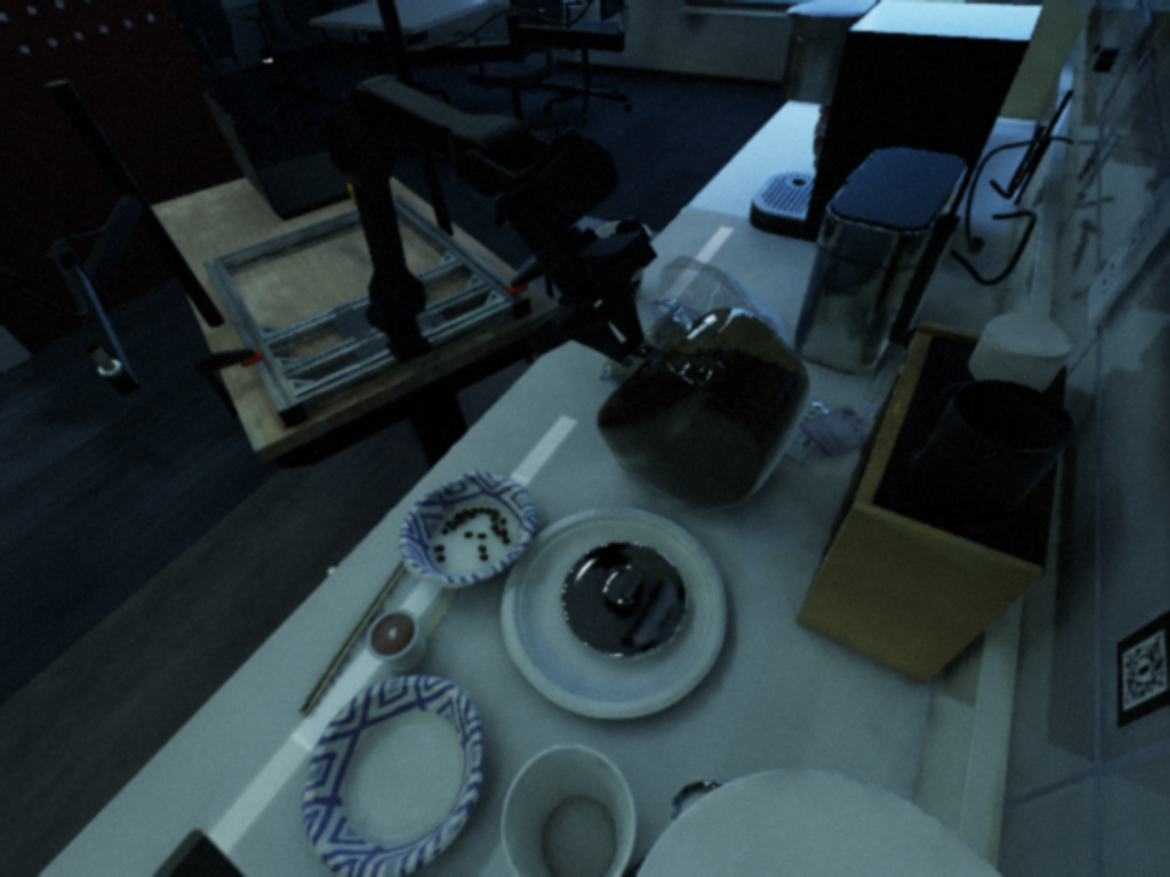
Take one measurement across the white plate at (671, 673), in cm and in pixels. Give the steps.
True size ≈ 22.3 cm
Edge pixels: (500, 612), (725, 612)
Size in pixels = 725 - 500 = 225 px
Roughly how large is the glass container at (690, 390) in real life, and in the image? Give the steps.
True size ≈ 22.3 cm
Edge pixels: (634, 476), (776, 334)
Size in pixels = √((776 - 634)² + (476 - 334)²) = 201 px
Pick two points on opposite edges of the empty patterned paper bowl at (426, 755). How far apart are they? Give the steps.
True size ≈ 14.8 cm
Edge pixels: (305, 776), (482, 776)
Size in pixels = 482 - 305 = 177 px
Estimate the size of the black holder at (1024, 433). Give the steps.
True size ≈ 11.0 cm
Edge pixels: (939, 525), (1032, 387)
Size in pixels = √((1032 - 939)² + (525 - 387)²) = 166 px
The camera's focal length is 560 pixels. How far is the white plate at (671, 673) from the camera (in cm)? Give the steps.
Depth = focal length × true size / size in pixels = 560 × 22.3 / 225 = 55.5 cm
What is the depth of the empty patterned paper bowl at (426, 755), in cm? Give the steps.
Depth = focal length × true size / size in pixels = 560 × 14.8 / 177 = 46.8 cm
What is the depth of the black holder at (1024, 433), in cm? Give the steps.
Depth = focal length × true size / size in pixels = 560 × 11.0 / 166 = 37.1 cm
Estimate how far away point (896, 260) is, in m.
0.66
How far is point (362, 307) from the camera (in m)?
1.11
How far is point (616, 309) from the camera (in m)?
0.64
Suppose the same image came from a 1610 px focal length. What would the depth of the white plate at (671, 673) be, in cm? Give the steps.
Depth = focal length × true size / size in pixels = 1610 × 22.3 / 225 = 159.6 cm
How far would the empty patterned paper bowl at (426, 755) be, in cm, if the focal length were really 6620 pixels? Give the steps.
Depth = focal length × true size / size in pixels = 6620 × 14.8 / 177 = 553.5 cm
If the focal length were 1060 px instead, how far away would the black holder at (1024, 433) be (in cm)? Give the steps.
Depth = focal length × true size / size in pixels = 1060 × 11.0 / 166 = 70.2 cm
